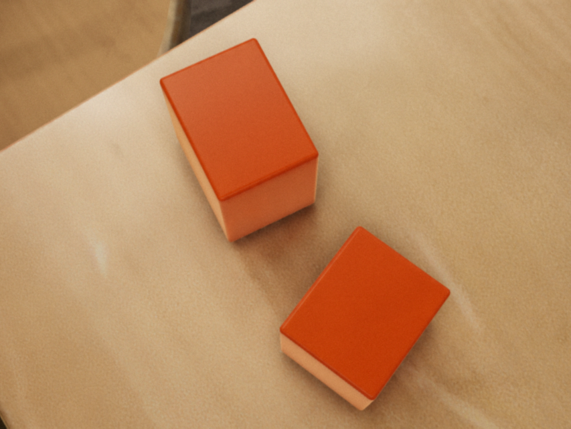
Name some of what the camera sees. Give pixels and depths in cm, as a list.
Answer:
- orange-red block (380, 299): 20.4 cm

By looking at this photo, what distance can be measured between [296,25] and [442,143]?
5.7 centimetres

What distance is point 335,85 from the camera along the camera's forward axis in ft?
0.843

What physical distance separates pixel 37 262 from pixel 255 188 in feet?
0.236

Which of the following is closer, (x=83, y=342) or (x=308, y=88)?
(x=83, y=342)

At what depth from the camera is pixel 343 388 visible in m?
0.213

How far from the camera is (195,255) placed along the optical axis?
0.793 ft

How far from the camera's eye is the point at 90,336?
235 mm

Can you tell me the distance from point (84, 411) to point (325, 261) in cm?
7.6

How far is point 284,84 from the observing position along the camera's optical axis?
0.257 metres

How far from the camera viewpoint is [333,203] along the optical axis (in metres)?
0.246

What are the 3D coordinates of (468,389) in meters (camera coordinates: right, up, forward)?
(0.049, -0.046, 0.230)

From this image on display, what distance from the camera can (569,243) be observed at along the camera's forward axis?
9.51 inches

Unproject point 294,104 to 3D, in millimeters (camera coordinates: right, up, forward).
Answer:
(3, 32, 255)

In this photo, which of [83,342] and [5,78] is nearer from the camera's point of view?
[83,342]

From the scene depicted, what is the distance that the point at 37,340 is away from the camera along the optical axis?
23.5 centimetres

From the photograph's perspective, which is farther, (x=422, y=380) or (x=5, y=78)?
(x=5, y=78)

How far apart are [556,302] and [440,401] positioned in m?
0.042
